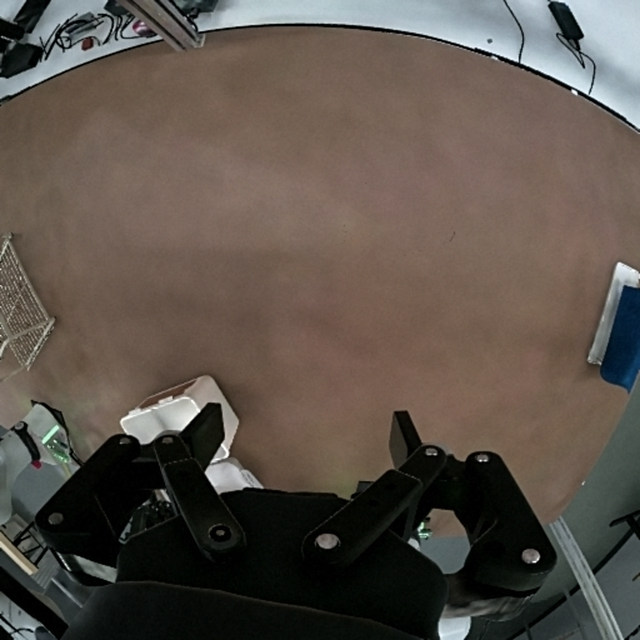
wrist-cam end effector alignment to pixel column 423, row 291 = Right: 167mm, up: 29mm.
gap fingertips pixel column 268, row 349 = 440mm.
pixel column 245, row 320 left-right relation to gripper = Left.
